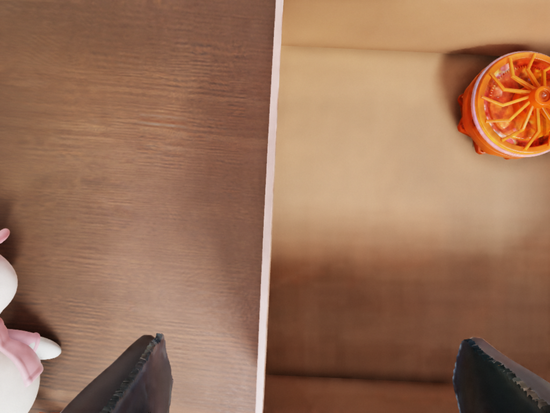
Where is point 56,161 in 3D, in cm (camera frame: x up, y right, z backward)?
(2.5, -12.1, -22.4)

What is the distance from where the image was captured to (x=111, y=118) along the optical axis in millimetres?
224

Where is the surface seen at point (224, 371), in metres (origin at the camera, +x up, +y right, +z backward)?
(-0.090, -0.028, -0.223)

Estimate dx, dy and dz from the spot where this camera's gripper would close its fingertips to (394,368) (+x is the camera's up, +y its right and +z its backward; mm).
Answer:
(-56, 57, -133)

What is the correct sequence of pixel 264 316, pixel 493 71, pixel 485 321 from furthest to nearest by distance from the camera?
1. pixel 485 321
2. pixel 493 71
3. pixel 264 316

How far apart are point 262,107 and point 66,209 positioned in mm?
122

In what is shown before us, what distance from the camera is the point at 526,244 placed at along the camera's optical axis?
22.0 centimetres

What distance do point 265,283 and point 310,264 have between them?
0.340 feet

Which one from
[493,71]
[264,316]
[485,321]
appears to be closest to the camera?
[264,316]

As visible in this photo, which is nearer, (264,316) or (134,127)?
(264,316)

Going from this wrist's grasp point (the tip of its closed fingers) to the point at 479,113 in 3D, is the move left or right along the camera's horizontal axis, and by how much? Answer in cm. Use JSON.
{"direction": "right", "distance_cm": 9.1}

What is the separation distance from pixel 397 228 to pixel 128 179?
15.0cm

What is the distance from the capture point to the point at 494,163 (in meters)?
0.221

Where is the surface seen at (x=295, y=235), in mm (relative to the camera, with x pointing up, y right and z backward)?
(-16, 11, -220)

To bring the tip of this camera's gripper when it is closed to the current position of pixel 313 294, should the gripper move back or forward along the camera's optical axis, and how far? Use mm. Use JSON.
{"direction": "forward", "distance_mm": 134}

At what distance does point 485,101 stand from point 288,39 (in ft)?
0.342

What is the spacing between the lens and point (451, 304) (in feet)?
0.722

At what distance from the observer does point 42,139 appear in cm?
22.4

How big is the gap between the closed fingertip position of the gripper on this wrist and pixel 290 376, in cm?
14.5

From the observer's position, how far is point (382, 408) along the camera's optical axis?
0.188 meters

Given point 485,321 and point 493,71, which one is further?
point 485,321

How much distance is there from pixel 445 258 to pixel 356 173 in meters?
0.066

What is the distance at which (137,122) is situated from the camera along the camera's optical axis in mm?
224

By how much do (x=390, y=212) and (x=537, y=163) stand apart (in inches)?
3.32

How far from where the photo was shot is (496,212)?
0.724 ft

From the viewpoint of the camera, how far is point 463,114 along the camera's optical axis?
0.211m
